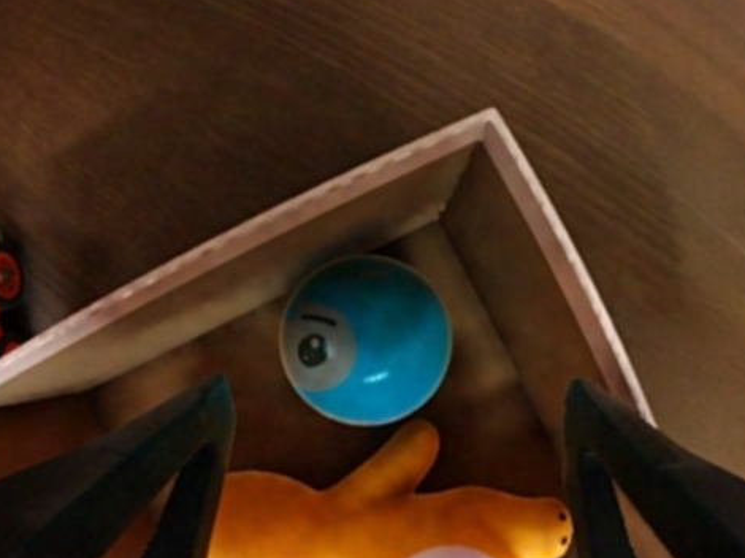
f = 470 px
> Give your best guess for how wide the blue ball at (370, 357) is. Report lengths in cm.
around 5.5 centimetres
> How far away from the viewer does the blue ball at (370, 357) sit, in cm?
around 13.0 centimetres
